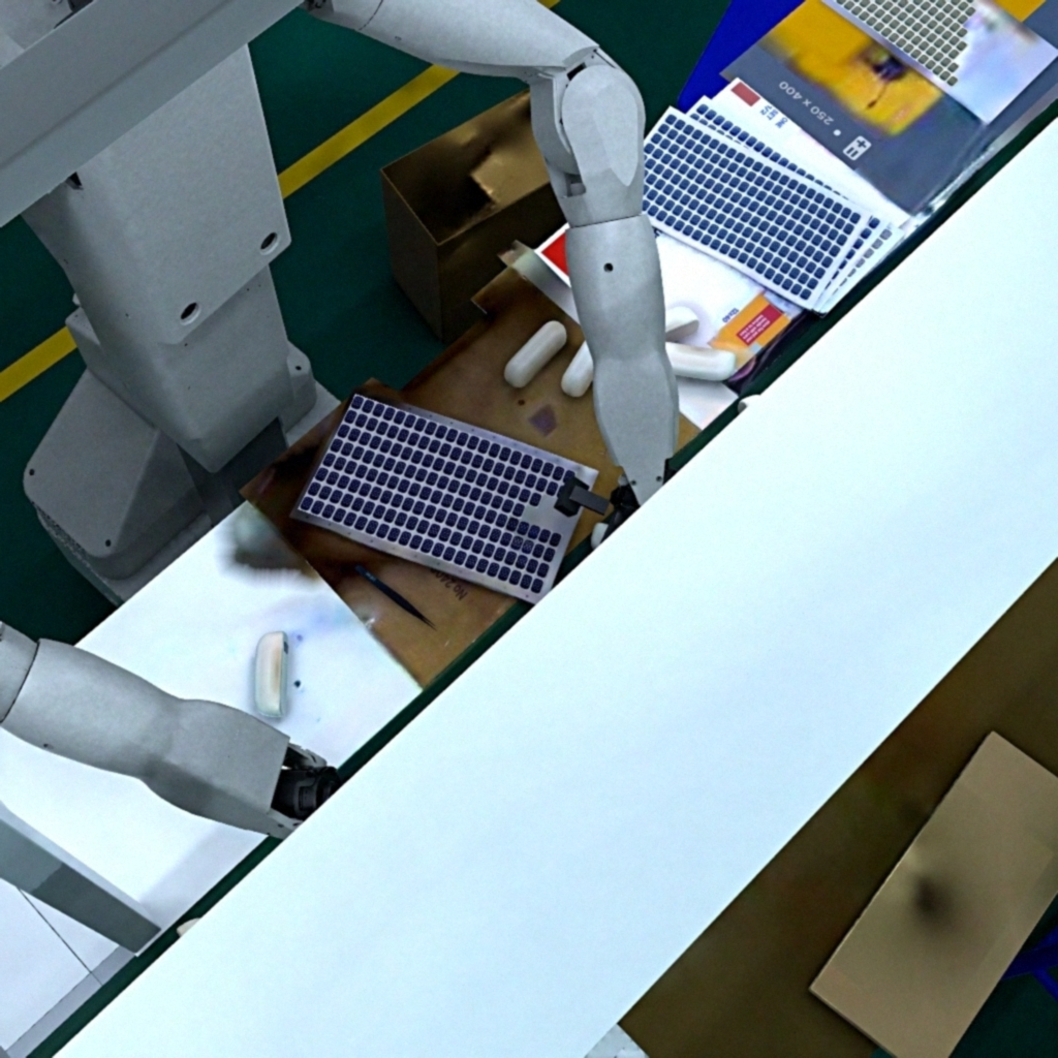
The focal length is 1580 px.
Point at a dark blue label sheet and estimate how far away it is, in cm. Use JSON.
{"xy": [433, 477], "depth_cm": 210.5}
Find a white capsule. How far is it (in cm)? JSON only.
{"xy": [538, 353], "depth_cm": 214.1}
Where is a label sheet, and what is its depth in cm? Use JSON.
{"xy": [711, 112], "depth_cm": 232.7}
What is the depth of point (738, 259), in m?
2.232
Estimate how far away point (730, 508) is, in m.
1.438
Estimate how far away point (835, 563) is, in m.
1.420
